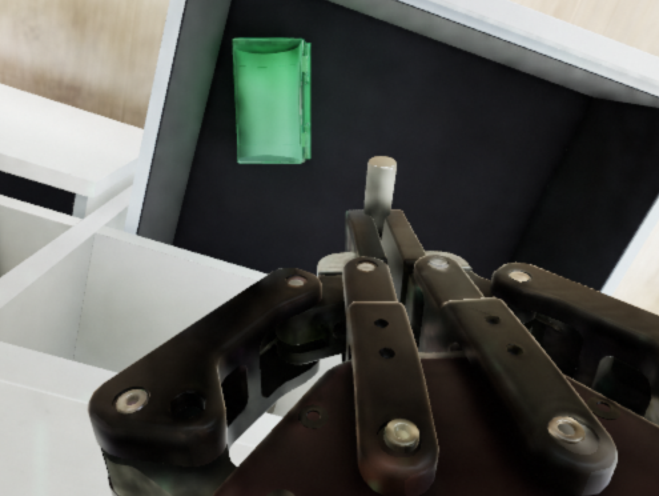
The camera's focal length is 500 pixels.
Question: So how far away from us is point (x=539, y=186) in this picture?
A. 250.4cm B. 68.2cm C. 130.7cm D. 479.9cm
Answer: B

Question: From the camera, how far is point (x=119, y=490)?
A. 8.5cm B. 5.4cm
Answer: A

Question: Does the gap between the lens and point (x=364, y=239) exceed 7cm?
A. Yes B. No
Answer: A

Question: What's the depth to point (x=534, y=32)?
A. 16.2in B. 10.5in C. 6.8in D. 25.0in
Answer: A

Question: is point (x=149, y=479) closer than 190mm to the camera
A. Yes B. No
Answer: A

